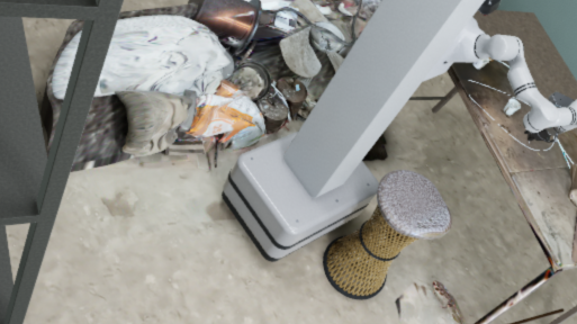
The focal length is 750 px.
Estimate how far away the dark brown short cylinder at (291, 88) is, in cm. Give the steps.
True size ≈ 15.9 cm
Edge pixels: (284, 76), (301, 105)
Size in the image = √((301 - 284)² + (105 - 76)²) = 34 px
Distance from the camera = focal length × true size / size in the image = 750 × 15.9 / 34 = 350.7 cm
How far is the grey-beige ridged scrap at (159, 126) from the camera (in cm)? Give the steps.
True size ≈ 25.3 cm
Edge pixels: (158, 91), (161, 152)
Size in the image = √((161 - 158)² + (152 - 91)²) = 61 px
Distance from the camera = focal length × true size / size in the image = 750 × 25.3 / 61 = 311.1 cm
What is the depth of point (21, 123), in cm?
134.2
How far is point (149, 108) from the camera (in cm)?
279.9
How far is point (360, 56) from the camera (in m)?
2.52
